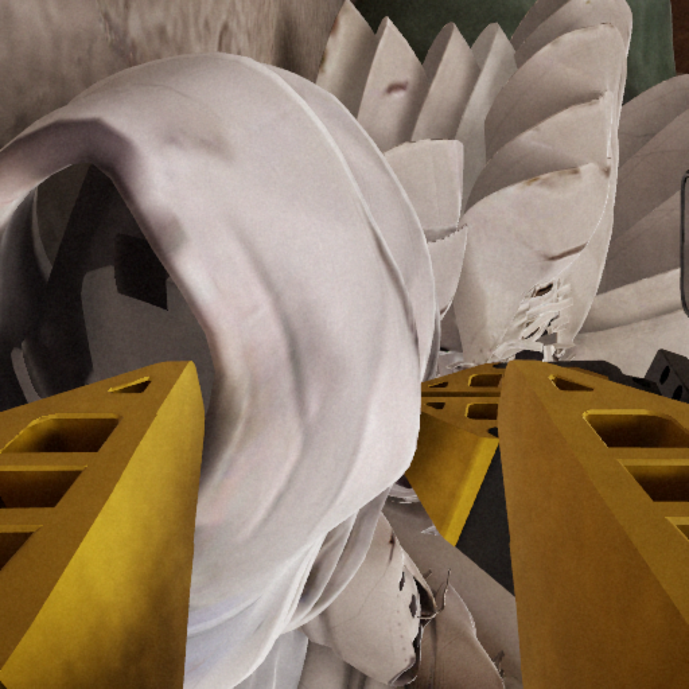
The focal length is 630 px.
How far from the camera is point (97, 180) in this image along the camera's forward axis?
18.1 centimetres

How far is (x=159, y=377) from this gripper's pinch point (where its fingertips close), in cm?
3.0

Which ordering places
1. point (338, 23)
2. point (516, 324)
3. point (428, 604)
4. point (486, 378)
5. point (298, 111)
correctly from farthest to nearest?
point (428, 604), point (516, 324), point (338, 23), point (486, 378), point (298, 111)

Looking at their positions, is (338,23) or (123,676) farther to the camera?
(338,23)

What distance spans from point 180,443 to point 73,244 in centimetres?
11.4

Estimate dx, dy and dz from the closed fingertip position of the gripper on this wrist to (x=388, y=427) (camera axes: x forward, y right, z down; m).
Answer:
(0.047, 0.009, 0.014)

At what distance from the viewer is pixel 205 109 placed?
0.368 ft

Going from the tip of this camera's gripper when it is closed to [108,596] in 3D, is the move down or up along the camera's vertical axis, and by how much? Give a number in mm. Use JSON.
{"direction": "down", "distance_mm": 19}

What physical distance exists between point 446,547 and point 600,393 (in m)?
1.110

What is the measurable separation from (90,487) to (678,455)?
0.203ft

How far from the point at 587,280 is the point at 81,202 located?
0.394m

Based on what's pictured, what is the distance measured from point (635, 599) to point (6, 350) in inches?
6.26

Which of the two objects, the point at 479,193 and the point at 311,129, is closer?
the point at 311,129

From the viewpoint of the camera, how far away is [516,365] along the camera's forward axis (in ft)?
0.312

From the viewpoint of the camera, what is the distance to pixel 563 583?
7.2 centimetres

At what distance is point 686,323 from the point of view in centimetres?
45.5

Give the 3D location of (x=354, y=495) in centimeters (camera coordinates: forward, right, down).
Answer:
(15.7, 0.3, 3.8)

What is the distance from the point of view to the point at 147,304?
0.559 feet

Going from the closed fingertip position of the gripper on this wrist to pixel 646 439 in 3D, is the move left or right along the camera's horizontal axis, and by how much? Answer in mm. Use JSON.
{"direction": "right", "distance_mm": 38}

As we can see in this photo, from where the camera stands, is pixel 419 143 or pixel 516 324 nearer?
pixel 419 143

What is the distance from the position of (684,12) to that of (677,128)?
116.5 centimetres

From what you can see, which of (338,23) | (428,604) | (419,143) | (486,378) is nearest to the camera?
(486,378)

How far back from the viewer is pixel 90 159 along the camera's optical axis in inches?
3.91

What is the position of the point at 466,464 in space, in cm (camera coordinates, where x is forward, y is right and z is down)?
(16.3, 3.2, 3.1)

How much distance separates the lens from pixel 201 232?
0.329 feet

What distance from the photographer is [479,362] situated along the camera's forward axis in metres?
0.484

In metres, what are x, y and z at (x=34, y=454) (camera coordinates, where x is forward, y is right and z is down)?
(0.069, -0.034, 0.012)
